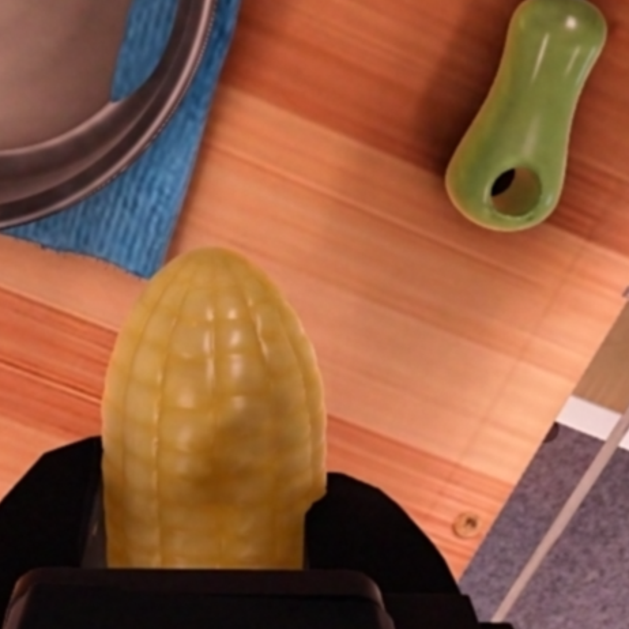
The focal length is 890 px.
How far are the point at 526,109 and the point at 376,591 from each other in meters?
0.13

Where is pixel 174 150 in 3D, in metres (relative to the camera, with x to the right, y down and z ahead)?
(-0.029, -0.033, 0.183)

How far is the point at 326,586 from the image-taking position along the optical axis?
65 mm

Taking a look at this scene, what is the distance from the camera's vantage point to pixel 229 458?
0.11 m

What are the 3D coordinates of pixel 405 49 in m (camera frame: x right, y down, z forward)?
(0.018, -0.054, 0.188)

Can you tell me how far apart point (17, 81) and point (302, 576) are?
0.14 metres

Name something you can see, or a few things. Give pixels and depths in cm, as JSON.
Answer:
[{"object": "yellow corn cob", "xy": [238, 349], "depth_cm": 10.9}]

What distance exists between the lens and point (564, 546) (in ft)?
2.88

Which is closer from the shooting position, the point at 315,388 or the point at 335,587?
the point at 335,587

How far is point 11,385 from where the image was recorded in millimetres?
205

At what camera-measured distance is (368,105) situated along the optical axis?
0.19 m

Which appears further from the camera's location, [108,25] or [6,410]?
[6,410]

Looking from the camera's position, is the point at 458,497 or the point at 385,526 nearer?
the point at 385,526

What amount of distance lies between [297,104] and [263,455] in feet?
0.33

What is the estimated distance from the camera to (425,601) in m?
0.10

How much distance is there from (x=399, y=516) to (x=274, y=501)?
0.056ft

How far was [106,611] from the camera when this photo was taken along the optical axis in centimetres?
6.0

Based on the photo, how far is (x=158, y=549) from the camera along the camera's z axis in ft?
0.38
